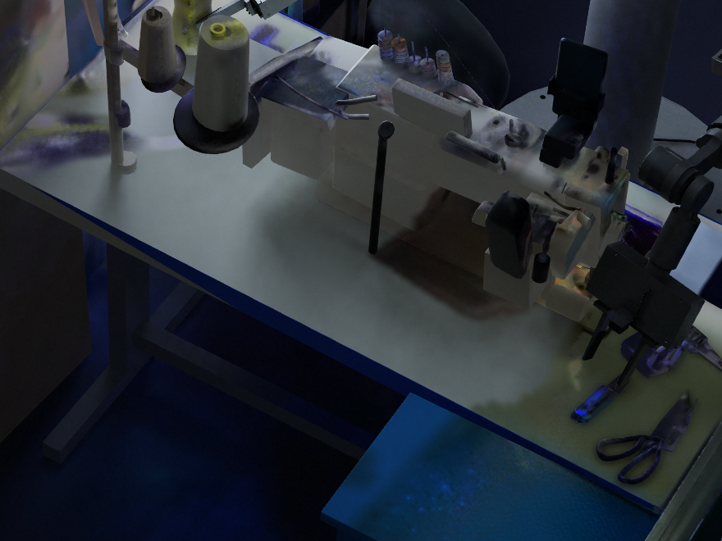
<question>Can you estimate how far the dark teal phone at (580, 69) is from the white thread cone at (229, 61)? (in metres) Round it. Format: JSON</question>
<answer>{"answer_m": 0.5}</answer>
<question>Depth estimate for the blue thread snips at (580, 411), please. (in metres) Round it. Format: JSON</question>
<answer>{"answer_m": 4.1}</answer>
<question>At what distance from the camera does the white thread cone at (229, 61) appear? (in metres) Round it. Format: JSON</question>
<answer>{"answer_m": 4.0}</answer>
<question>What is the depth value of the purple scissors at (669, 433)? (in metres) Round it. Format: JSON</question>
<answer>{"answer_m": 4.1}</answer>
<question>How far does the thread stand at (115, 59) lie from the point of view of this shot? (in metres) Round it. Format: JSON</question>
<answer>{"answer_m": 4.2}</answer>
